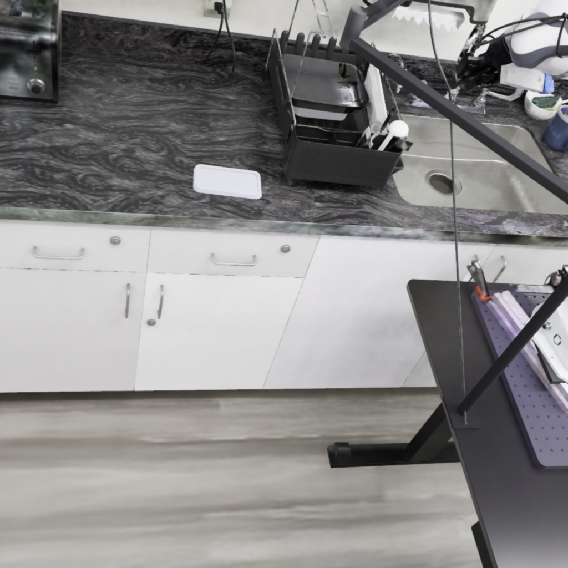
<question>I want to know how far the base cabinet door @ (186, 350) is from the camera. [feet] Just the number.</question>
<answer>6.3</answer>
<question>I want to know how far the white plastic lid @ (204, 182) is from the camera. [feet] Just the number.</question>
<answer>5.1</answer>
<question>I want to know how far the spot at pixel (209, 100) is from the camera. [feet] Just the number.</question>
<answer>5.8</answer>
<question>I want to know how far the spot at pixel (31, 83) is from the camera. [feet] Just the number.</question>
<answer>5.1</answer>
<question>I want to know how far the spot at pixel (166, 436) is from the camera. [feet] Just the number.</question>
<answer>6.8</answer>
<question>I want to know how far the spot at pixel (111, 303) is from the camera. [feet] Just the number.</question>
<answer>5.6</answer>
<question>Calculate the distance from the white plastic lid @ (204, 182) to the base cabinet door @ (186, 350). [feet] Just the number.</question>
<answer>1.8</answer>
